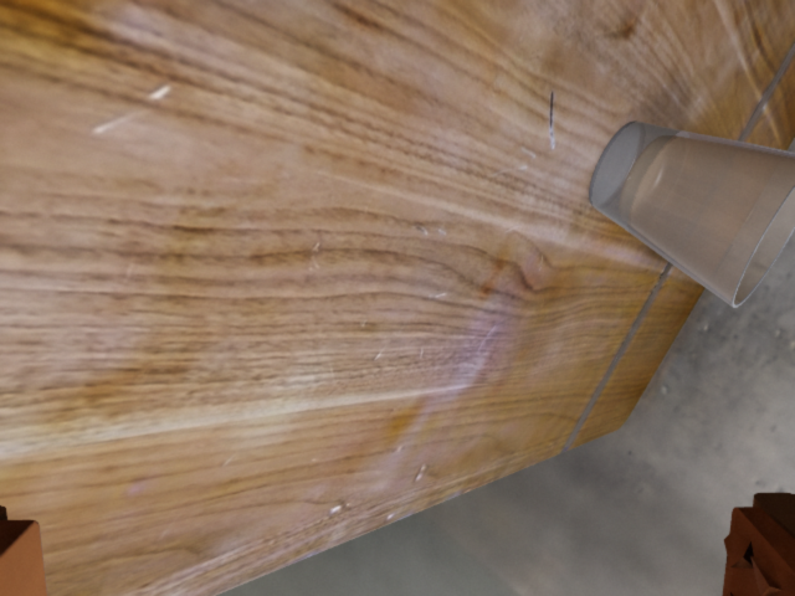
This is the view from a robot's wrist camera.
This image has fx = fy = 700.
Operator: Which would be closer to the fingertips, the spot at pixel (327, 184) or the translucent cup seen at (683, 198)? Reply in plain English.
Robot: For the spot at pixel (327, 184) versus the translucent cup seen at (683, 198), the item nearer the tool tip is the spot at pixel (327, 184).
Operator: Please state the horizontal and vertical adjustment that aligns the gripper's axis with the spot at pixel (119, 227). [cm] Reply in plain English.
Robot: To center the spot at pixel (119, 227) on the tool axis, the gripper moves 7.4 centimetres to the left and 1.9 centimetres up.
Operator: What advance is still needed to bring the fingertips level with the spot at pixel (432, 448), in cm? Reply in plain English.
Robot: Along the gripper's pointing direction, the spot at pixel (432, 448) lies ahead of the fingertips by 37.1 centimetres.
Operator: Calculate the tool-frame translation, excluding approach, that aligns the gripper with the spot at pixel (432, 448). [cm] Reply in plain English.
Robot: The alignment correction needed for the spot at pixel (432, 448) in the gripper's own frame is 3.3 centimetres to the right and 14.6 centimetres down.
